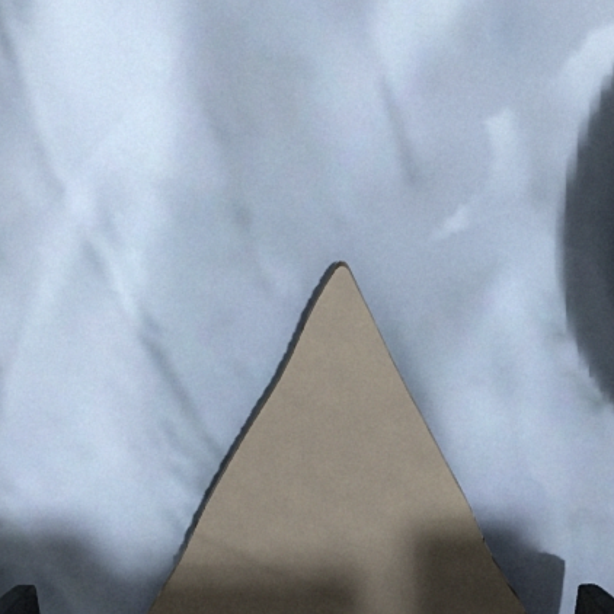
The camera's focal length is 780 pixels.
Point [348, 421] closer than 2.1in to the lens?
=> No.
Say the depth of point [248, 431].
=> Approximately 5.0in.
Can you tell how far point [370, 431] is from the camera?
=> Approximately 5.0in.
Tell me how far it is between point [376, 565] and point [370, 431].
=> Approximately 1.0in.
Is it more than 3.4in from the camera to point [419, 521]?
=> Yes.
Tell me how far into the scene point [278, 565] sits, measured from the camera.
=> Approximately 5.4in.
